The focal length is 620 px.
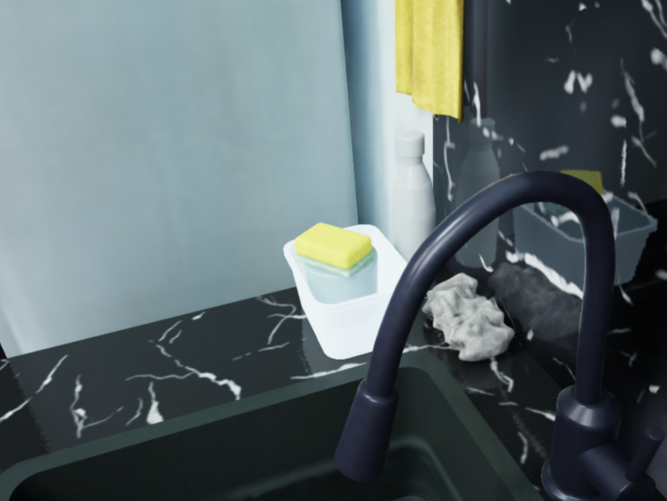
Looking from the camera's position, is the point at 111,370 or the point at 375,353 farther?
the point at 111,370

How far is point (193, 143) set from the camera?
0.819 metres

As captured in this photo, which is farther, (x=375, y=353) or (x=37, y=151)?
(x=37, y=151)

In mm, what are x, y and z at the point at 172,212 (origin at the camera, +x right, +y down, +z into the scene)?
(-223, -52, 854)

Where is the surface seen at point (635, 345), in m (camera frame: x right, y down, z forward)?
(0.229, 0.072, 0.469)

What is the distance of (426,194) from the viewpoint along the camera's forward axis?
0.701 metres

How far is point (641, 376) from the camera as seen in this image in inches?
18.51

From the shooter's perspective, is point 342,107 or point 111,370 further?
point 342,107

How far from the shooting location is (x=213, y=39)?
76.6cm

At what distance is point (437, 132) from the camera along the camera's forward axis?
0.722 metres

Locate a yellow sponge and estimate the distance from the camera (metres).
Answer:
(348, 249), 0.641 metres

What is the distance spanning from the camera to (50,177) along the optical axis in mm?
783

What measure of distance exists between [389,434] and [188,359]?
0.347 m

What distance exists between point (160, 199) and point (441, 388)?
1.522 feet

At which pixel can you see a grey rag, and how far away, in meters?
[457, 302], 0.648 meters

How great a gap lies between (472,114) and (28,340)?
67.9 cm

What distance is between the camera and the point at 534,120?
531mm

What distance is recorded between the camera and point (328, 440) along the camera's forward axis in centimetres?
64.2

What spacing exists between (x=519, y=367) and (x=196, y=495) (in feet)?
1.140
